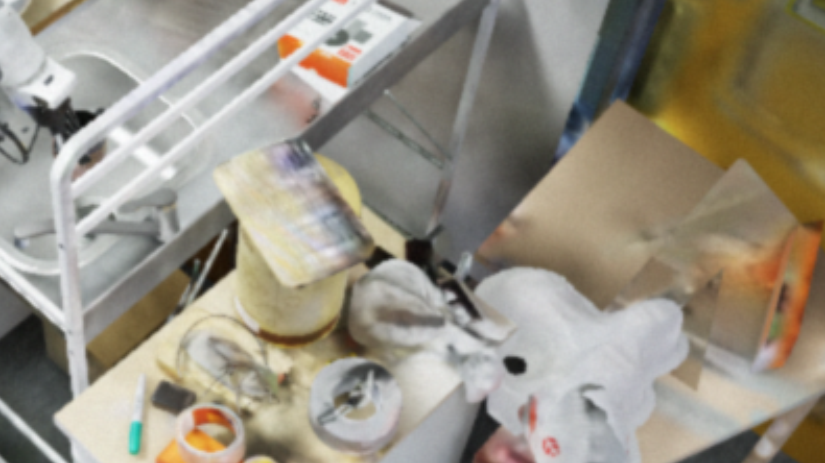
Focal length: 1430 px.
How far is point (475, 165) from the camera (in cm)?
319.1
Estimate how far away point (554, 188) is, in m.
2.554
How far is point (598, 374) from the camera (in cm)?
220.4
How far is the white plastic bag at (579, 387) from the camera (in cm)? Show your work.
Real size ≈ 33.4 cm
Edges: (461, 359), (655, 406)
Size in pixels = √((655 - 461)² + (406 - 359)²) = 200 px
Depth = focal length · real size / size in pixels = 1430 · 33.4 / 200 = 238.8 cm
